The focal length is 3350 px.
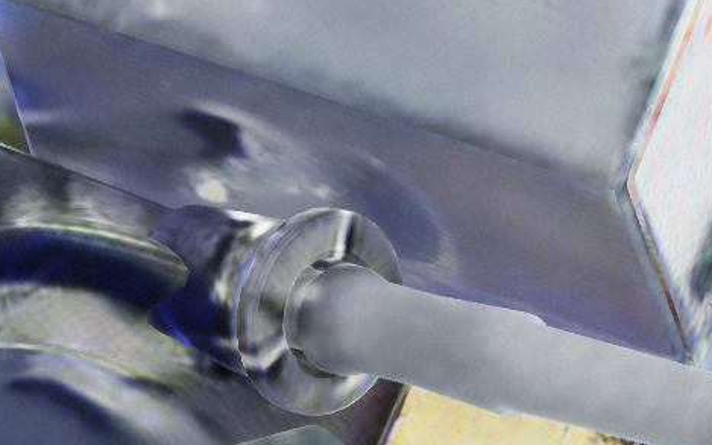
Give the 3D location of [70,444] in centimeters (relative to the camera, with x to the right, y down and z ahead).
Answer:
(-6.0, 4.7, 70.4)

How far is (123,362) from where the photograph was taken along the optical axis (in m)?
0.70

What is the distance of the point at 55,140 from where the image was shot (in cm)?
77.5

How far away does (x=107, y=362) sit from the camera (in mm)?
692

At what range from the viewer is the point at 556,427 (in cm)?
74.3

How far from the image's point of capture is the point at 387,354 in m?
0.67

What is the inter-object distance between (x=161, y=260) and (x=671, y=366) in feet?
0.42

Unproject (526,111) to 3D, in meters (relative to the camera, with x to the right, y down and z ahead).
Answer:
(0.035, -0.023, 0.687)

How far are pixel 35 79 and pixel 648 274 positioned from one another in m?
0.14

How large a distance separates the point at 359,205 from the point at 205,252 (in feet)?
0.16

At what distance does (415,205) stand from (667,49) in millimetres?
73

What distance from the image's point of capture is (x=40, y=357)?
0.70 meters

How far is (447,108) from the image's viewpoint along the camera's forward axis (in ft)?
2.26

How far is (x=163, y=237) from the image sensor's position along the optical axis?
2.350 feet

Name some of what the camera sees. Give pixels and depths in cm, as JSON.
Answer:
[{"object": "grey soldering iron", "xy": [645, 392], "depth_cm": 62.8}]
